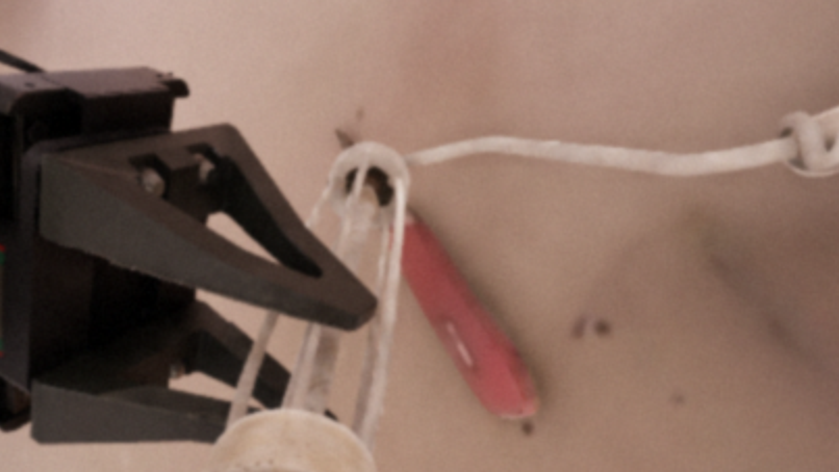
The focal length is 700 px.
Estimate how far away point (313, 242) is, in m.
0.188
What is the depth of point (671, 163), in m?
0.232
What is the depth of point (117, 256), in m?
0.166
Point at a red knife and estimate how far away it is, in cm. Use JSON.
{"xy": [421, 269], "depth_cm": 40.3}
